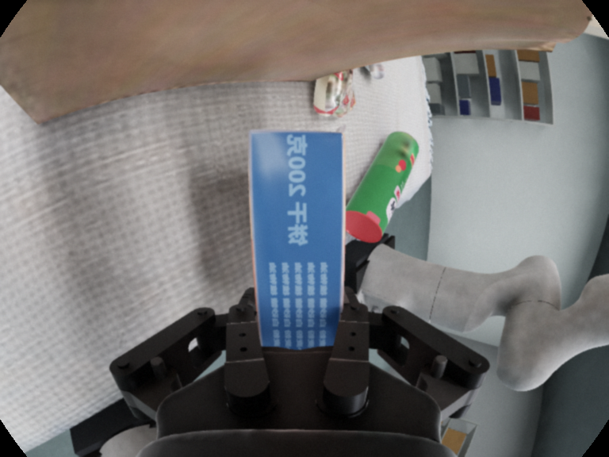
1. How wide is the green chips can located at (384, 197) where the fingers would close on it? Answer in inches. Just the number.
2.5
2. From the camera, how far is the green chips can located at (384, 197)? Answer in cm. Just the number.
33.0
